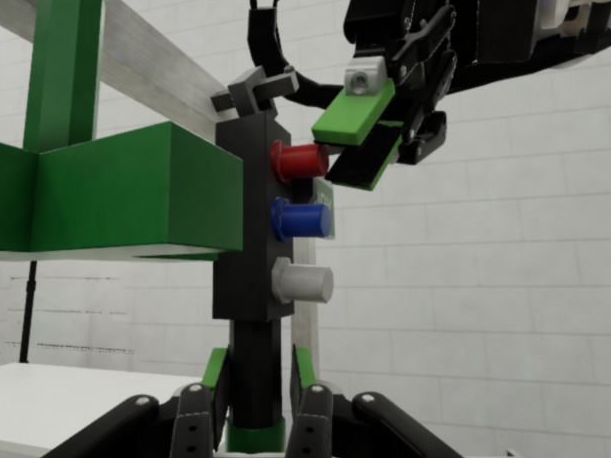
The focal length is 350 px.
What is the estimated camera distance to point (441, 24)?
17.9 cm

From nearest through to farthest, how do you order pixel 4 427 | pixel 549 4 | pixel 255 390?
pixel 255 390
pixel 549 4
pixel 4 427

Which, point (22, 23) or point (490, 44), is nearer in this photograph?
point (22, 23)

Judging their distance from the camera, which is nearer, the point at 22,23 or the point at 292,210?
the point at 22,23

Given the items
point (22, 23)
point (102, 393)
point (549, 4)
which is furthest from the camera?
point (102, 393)

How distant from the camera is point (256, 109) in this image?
0.595ft

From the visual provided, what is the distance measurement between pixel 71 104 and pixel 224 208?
5.0 centimetres

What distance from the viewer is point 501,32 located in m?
0.20

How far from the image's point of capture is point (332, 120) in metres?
0.16

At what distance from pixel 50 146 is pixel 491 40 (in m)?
0.23

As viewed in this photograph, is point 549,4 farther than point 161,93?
Yes

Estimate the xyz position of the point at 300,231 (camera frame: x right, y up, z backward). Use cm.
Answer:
(-0.3, -0.1, -16.6)

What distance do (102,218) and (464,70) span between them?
1.020 feet

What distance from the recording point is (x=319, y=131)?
0.15 m

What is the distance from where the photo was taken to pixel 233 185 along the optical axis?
0.243ft

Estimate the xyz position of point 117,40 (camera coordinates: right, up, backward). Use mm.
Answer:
(-77, 77, -135)

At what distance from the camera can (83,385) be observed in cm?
127.9

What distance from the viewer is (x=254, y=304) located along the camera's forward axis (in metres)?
0.16

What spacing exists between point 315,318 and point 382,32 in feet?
0.82

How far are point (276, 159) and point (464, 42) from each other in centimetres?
14.7

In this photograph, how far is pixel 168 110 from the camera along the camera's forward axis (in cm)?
17.9

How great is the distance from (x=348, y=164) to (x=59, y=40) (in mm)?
129

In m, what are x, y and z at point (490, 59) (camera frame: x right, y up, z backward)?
(0.108, 0.100, -0.213)
